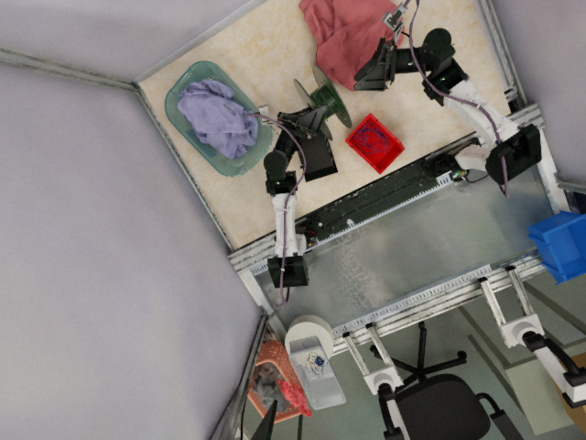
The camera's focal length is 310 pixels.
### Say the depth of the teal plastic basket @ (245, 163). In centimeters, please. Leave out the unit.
116.8

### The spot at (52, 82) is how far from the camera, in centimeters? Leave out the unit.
82.5

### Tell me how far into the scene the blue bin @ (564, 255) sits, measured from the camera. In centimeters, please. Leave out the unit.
115.8

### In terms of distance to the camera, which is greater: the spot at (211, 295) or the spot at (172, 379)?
spot at (211, 295)

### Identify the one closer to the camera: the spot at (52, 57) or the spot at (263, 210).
spot at (52, 57)

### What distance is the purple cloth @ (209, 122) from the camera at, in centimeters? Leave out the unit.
108.9

